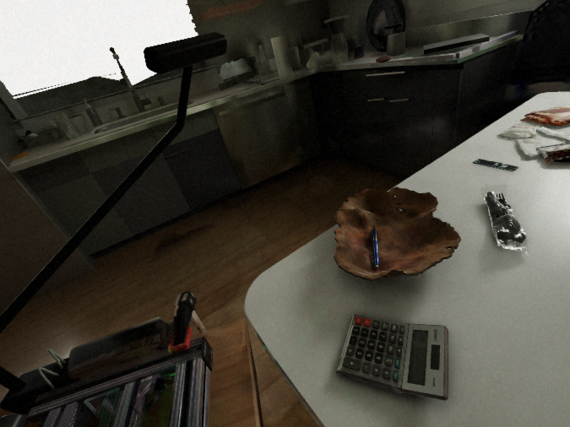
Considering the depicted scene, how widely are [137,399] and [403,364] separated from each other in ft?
1.23

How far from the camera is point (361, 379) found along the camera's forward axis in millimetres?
383

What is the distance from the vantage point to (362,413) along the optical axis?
14.10 inches

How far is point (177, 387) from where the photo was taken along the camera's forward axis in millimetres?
393

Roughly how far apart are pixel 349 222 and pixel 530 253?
34.3cm

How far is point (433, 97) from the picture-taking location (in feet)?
5.26

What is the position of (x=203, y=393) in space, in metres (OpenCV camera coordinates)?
(-0.117, 0.262, 0.407)

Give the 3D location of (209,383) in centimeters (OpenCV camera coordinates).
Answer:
(-11.3, 25.7, 42.3)

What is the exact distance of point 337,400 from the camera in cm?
37.8

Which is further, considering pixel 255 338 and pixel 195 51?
pixel 255 338

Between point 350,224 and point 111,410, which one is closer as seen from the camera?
point 111,410

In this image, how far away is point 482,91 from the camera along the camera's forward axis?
61.29 inches

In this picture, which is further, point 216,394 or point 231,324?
point 231,324

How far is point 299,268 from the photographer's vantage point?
61.2cm

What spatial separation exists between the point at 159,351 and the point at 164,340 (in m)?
0.02

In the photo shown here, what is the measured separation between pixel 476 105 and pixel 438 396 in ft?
5.82

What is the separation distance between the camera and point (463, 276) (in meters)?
0.49
